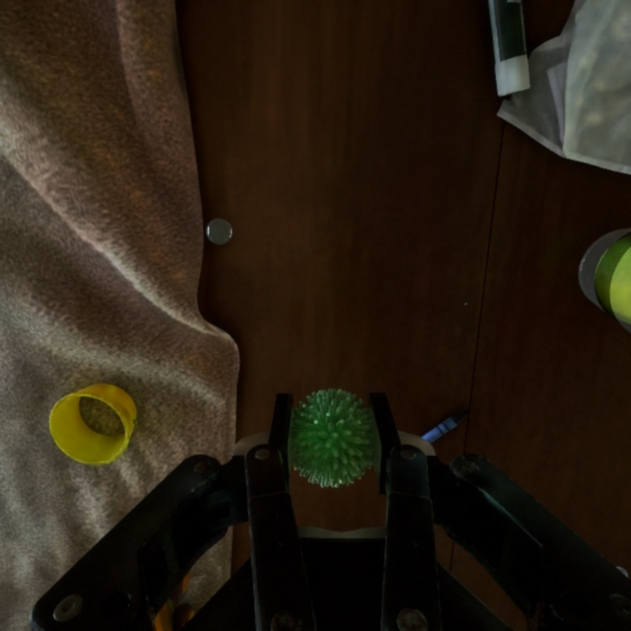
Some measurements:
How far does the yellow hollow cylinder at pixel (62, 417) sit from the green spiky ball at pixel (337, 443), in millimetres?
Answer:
259 mm
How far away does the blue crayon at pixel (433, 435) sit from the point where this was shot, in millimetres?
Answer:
338 mm
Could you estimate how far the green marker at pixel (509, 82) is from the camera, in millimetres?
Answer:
257 mm
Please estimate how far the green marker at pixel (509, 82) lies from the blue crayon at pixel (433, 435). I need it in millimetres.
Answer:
254 mm
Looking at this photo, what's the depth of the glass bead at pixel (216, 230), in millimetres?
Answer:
295 mm
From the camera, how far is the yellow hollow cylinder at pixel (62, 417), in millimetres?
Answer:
321 mm
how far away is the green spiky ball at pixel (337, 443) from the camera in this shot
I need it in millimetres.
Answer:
161 mm
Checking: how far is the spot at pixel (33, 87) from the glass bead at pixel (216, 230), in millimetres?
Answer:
130 mm
